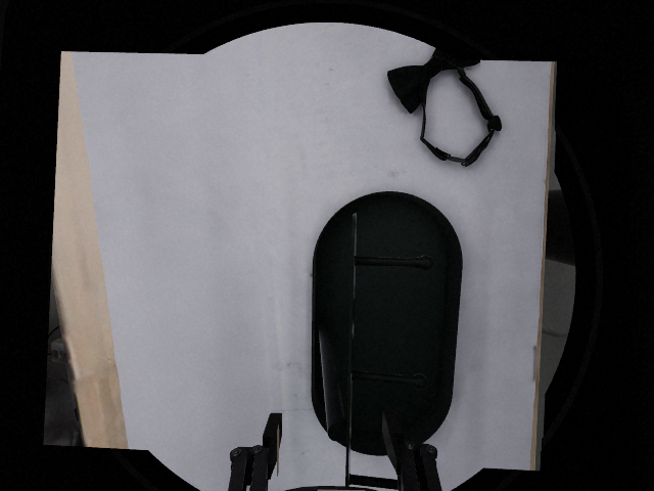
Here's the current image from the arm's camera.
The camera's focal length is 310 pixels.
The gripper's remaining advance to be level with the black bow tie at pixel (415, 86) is 16.6 centimetres.
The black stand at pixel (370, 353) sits 18.6 centimetres from the gripper's fingertips.
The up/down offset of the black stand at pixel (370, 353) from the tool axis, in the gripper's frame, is 4.5 centimetres down.
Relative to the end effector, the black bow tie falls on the right.
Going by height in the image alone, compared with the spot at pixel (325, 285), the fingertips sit lower.
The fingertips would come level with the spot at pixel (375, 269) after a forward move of 17.4 centimetres.
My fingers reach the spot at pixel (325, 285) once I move 0.5 centimetres left, 3.8 centimetres up and 17.4 centimetres forward.
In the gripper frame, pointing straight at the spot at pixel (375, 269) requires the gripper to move up.
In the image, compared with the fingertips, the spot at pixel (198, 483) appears lower.
